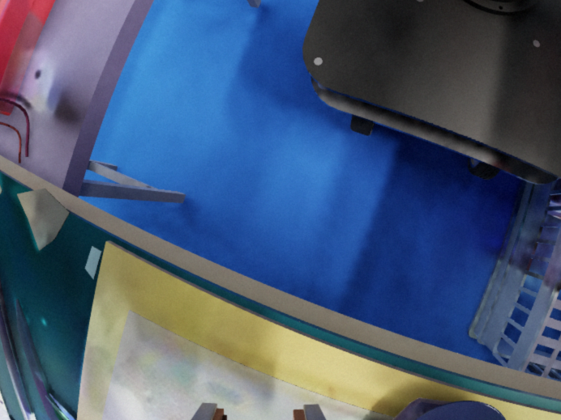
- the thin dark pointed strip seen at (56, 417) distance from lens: 146 millimeters
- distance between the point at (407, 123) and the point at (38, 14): 535 millimeters
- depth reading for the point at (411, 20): 463 millimeters
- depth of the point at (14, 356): 154 millimeters
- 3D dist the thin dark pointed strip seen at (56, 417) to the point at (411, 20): 585 millimeters
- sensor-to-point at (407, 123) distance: 558 millimeters
